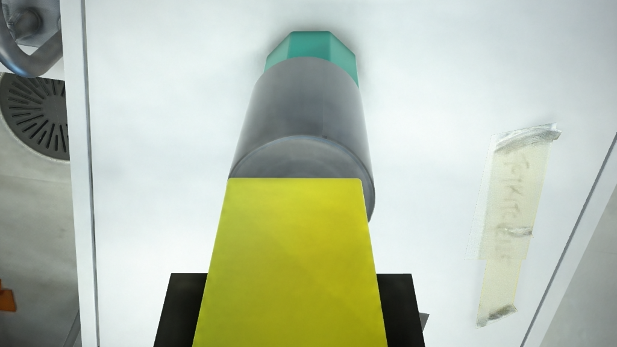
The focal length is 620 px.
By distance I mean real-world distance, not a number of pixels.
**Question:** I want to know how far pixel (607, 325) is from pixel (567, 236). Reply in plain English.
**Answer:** I'd say 131.6cm.

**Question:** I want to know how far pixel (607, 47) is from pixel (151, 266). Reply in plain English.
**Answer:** I'd say 24.0cm.

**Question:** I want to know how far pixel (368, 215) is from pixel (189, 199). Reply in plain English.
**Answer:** I'd say 14.3cm.

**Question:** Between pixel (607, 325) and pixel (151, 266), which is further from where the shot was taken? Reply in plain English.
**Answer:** Farther: pixel (607, 325)

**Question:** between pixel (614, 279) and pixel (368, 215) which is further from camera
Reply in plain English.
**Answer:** Probably pixel (614, 279).

